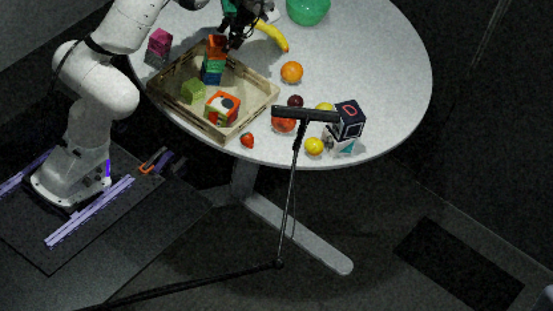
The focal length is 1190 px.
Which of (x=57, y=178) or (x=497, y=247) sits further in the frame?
(x=497, y=247)

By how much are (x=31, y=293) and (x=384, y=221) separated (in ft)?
5.774

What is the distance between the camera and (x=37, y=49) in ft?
15.130

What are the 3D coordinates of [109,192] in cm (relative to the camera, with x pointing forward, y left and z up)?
(318.0, 44.5, -9.8)

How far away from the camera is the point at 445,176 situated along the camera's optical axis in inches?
175.02

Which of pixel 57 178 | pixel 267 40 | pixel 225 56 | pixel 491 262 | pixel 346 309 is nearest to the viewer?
pixel 57 178

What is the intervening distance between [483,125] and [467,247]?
48.7 centimetres

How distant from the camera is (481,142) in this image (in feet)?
13.949

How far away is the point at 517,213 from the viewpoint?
433.2 cm

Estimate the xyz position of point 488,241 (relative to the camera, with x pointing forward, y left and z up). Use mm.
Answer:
(4443, -794, -321)

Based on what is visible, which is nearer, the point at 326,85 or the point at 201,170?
the point at 326,85

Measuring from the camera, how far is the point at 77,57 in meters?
2.919

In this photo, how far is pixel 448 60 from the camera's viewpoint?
4174mm

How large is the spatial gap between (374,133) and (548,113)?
72.7cm

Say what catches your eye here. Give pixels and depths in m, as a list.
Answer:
- blue block [214,80]: 3.603 m
- pink block [162,37]: 3.566 m
- green bowl [298,5]: 3.940 m

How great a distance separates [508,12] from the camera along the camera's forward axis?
12.730 ft

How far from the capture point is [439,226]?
14.552ft

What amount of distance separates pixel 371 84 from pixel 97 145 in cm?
105.9
